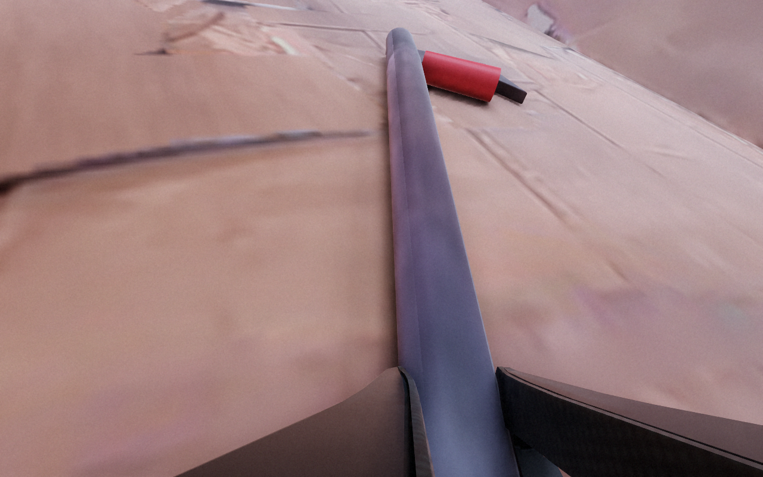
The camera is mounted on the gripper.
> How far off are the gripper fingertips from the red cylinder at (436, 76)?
about 194 millimetres
